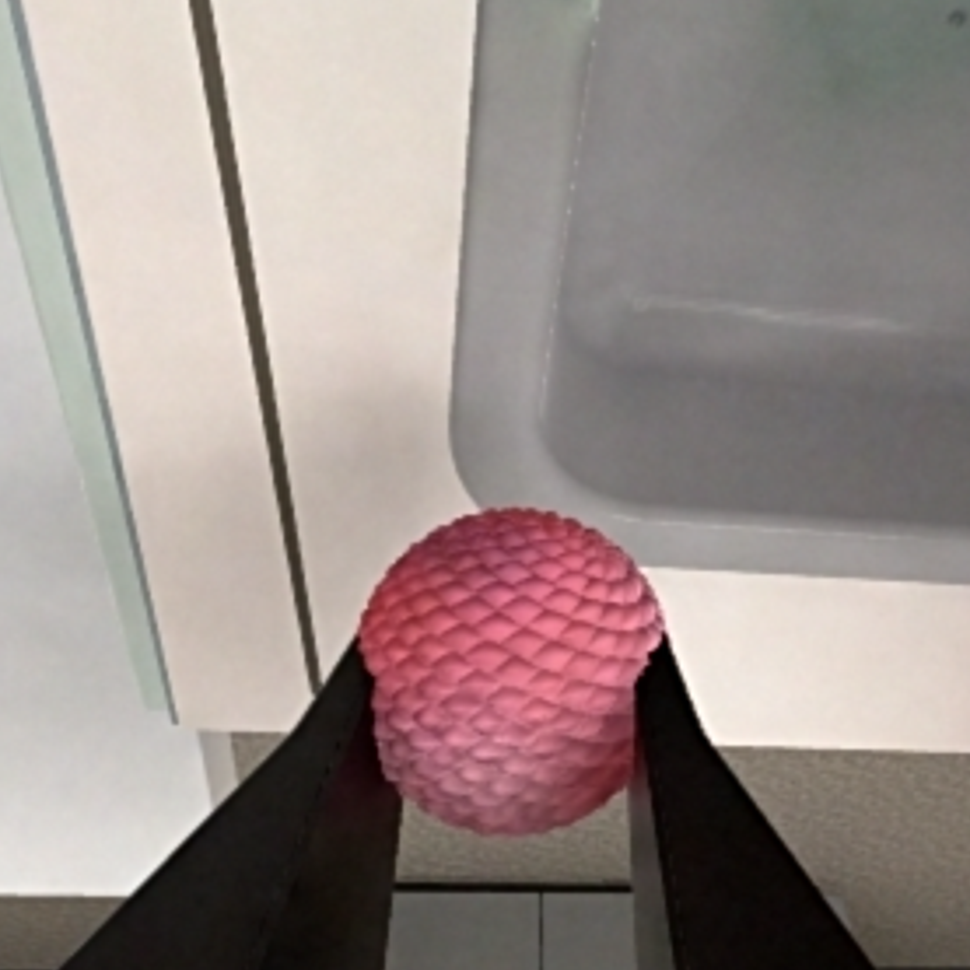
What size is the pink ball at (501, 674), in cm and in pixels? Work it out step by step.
Physical size ≈ 3.8 cm
Edge pixels: (463, 829), (542, 512)
Size in pixels = √((542 - 463)² + (829 - 512)²) = 327 px
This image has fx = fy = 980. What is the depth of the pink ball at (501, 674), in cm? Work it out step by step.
Distance from the camera = focal length · physical size / size in pixels = 980 · 3.8 / 327 = 11.4 cm
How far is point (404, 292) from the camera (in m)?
0.17
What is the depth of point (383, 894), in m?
0.12
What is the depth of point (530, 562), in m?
0.11
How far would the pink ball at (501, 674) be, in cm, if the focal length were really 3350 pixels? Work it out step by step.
Distance from the camera = focal length · physical size / size in pixels = 3350 · 3.8 / 327 = 38.9 cm
